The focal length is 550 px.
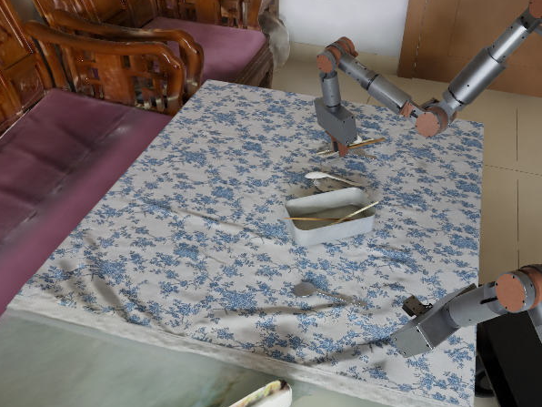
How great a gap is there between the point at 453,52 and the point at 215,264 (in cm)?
234.0

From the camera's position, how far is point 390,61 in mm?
3247

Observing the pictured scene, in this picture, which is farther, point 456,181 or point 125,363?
point 456,181

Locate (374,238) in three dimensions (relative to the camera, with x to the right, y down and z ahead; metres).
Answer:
(0.261, 0.087, 1.375)

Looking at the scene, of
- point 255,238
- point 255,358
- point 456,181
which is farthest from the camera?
point 456,181

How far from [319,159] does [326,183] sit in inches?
4.62

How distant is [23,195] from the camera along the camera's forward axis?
1.695 metres

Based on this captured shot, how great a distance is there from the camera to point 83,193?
1694mm

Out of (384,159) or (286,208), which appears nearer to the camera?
(286,208)

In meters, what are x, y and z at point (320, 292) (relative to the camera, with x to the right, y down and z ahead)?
(0.111, 0.200, 1.221)

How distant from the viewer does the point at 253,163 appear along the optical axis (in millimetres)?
1631

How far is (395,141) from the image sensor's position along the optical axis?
172.0cm

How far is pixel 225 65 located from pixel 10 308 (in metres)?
1.473

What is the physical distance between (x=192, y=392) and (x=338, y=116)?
32.00 inches

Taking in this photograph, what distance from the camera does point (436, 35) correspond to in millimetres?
3061

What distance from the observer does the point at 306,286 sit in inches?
48.39

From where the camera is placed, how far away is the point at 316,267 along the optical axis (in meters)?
1.298

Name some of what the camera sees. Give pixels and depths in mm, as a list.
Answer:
- metal spoon (301, 288): 1228 mm
